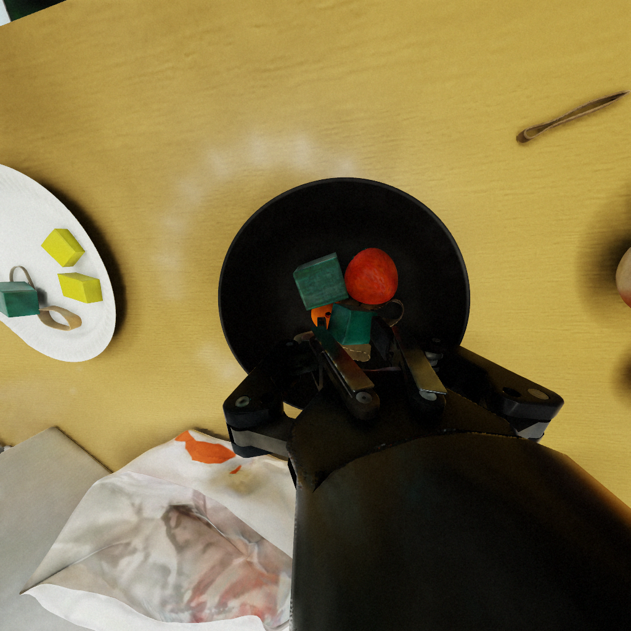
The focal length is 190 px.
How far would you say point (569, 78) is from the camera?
0.125 metres

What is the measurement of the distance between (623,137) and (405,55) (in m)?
0.162

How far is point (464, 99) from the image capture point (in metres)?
0.136

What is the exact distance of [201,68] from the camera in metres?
0.152

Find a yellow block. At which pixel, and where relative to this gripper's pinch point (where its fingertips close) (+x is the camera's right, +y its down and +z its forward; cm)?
(63,243), offset (-30.5, -8.9, 3.2)

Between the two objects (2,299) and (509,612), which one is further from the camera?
(2,299)

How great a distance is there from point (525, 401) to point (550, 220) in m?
0.170

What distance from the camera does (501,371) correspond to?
90mm

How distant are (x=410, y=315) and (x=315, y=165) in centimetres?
15.5

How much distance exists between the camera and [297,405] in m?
0.159

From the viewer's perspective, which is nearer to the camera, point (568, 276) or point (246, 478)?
point (568, 276)

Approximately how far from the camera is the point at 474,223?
0.516ft

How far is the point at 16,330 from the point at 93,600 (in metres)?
0.341

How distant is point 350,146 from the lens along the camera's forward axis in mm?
154

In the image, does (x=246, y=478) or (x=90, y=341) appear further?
(x=90, y=341)

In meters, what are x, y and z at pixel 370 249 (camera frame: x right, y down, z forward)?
(0.043, -0.052, 0.145)

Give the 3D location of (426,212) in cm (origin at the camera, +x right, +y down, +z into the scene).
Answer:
(6.1, -5.7, 10.3)

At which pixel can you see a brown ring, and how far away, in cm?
(45, 318), 24.9 cm

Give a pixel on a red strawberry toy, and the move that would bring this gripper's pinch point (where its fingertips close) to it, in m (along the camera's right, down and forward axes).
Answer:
[378, 284], offset (0.016, -0.032, -0.036)

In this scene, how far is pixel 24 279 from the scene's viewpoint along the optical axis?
24.2cm

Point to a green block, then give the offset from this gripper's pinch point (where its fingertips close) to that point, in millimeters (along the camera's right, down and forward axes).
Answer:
[318, 281], offset (-26, -38, -17)
